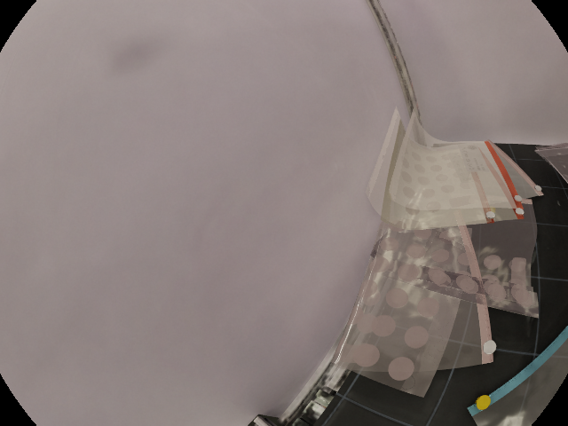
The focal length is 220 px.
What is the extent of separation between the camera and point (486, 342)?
143mm

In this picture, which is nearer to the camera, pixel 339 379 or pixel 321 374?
pixel 339 379

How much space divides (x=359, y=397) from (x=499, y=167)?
19.09 inches

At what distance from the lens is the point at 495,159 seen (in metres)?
0.326

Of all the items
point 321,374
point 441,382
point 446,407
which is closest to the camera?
point 446,407

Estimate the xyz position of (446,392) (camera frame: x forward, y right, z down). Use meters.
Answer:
(0.139, 0.173, 0.191)

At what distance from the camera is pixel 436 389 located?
0.489ft

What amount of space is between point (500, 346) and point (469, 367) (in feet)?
0.153

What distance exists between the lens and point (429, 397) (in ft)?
0.480

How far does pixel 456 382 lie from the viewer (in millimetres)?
141

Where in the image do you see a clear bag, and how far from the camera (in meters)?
(390, 298), 0.252 meters

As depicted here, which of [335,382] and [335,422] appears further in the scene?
[335,382]

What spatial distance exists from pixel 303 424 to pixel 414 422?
0.132 metres

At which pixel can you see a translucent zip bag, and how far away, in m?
(429, 175), 0.389 m

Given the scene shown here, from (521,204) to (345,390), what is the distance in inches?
15.51

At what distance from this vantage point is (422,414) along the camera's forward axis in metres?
0.134

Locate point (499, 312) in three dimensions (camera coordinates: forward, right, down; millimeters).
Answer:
(165, 264, 123)

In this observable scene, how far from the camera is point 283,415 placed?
22.2cm

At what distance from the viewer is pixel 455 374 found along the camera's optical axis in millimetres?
148
